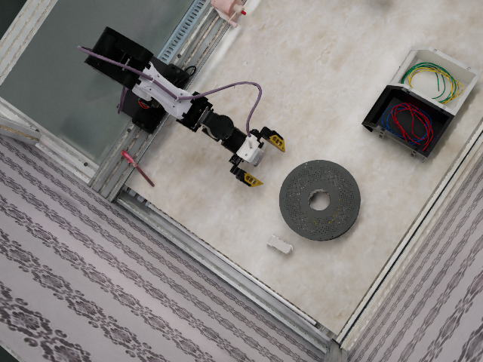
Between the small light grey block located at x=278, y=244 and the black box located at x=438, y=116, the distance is 0.51 m.
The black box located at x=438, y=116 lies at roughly 1.34 m from the camera.
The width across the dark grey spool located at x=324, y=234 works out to 0.20 m.
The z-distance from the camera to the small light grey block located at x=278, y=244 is 1.38 m.
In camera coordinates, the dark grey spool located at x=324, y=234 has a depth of 1.40 m.
